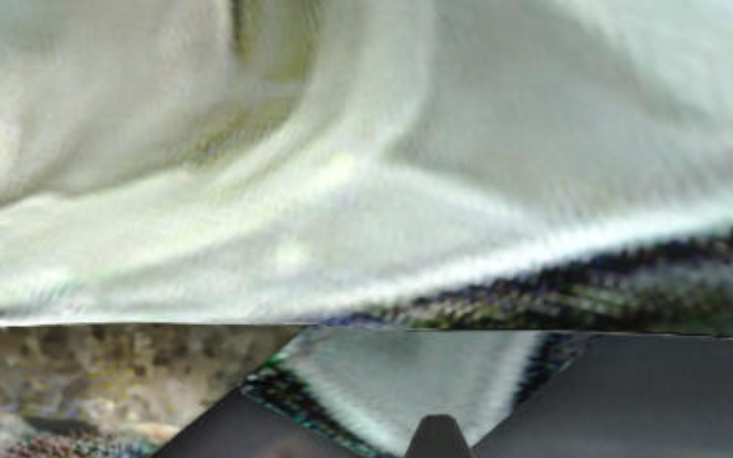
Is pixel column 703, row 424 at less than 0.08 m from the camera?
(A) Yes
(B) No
B

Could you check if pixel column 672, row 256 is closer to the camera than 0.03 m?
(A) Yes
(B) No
B

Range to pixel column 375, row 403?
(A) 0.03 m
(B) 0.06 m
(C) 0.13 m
C

